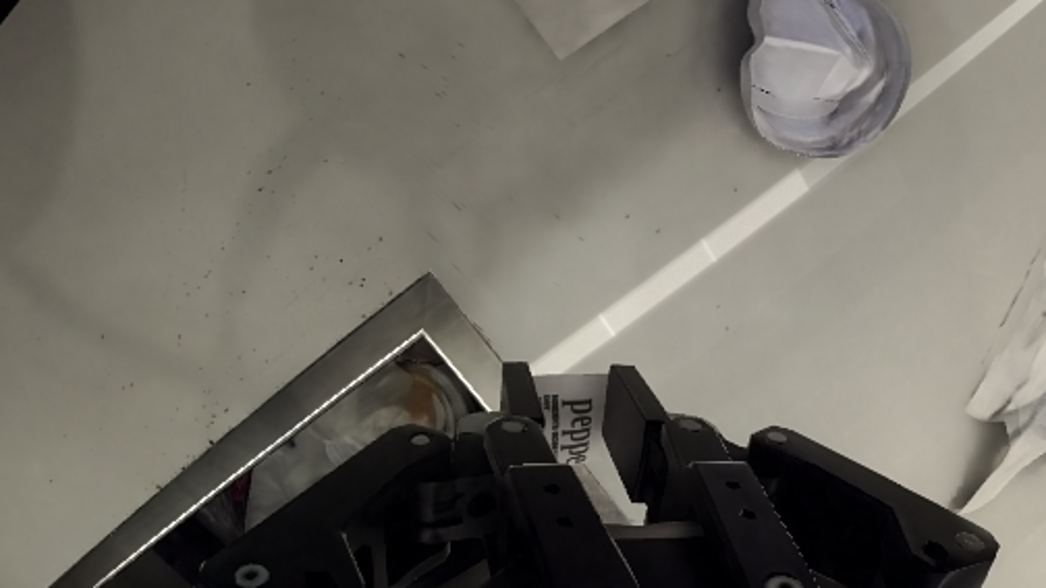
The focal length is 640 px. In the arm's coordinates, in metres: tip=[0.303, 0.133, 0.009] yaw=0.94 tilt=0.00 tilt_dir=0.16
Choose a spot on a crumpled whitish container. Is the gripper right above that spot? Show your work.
Crumpled whitish container: pixel (849, 67)
Spot straight below the gripper: (532, 317)
Offset right in the picture ≈ 0.114 m
Offset up in the picture ≈ 0.109 m
Picture right, in the arm's axes = (cos(yaw), sin(yaw)) = (cos(0.94), sin(0.94)) = (0.590, 0.808)
Picture up, in the arm's axes = (-sin(yaw), cos(yaw)) = (-0.808, 0.590)
Move = offset right × picture right + offset up × picture up = 0.114 × (0.590, 0.808) + 0.109 × (-0.808, 0.590) = (-0.021, 0.156) m
Goal = tip + move = (0.303, 0.133) + (-0.021, 0.156) = (0.282, 0.289) m
Length of the move = √((-0.021)² + 0.156²) = 0.157 m
Lined up (within 0.02 m)? 0.157 ≥ 0.02, so no
